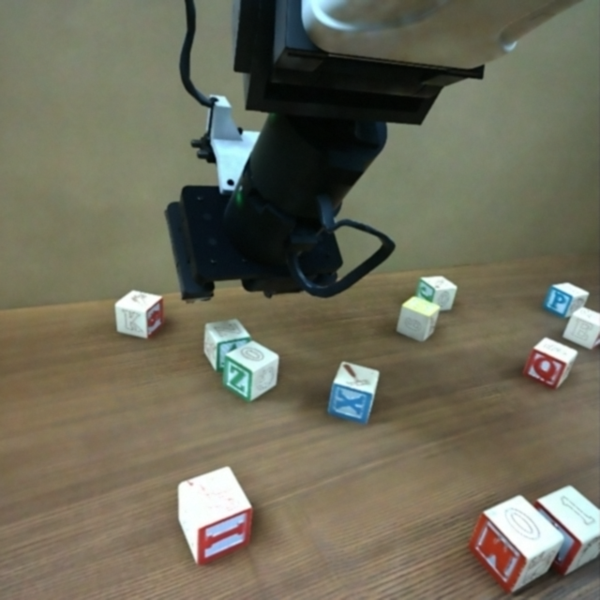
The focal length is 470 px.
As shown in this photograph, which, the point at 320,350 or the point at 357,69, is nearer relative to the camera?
the point at 357,69

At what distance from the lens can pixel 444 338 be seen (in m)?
0.48

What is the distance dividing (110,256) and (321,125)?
0.32 metres

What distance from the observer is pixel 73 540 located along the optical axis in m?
0.25

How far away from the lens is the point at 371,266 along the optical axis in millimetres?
249

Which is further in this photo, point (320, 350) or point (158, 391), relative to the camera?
point (320, 350)

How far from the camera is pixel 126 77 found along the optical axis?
39.7 centimetres

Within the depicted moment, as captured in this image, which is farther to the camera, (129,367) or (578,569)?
(129,367)

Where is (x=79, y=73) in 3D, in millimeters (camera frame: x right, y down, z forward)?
(-180, -184, 381)

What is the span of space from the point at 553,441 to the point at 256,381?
23.1 centimetres

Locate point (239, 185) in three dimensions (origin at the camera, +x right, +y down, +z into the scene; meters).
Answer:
(-0.034, -0.065, 0.266)

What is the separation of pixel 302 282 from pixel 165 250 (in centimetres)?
24.7

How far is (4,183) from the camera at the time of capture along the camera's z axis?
393mm

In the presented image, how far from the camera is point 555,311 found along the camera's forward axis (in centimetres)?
56.2

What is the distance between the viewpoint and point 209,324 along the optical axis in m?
0.40

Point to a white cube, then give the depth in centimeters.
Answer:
(226, 526), 23.9 centimeters

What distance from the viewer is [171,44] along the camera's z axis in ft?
1.31

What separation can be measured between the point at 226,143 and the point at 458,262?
452 mm
